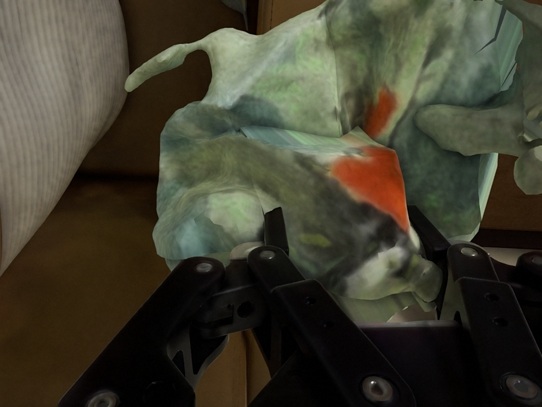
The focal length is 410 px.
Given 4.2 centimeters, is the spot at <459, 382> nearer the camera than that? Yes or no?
No.
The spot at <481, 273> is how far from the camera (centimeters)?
I'd estimate 11.3 centimeters.
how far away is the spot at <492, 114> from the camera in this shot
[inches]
Around 5.4 inches.
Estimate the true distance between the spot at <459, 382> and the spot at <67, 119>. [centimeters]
approx 38.9 centimeters
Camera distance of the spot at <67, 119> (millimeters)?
378 millimeters or so.
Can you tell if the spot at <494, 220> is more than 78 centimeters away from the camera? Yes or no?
Yes.
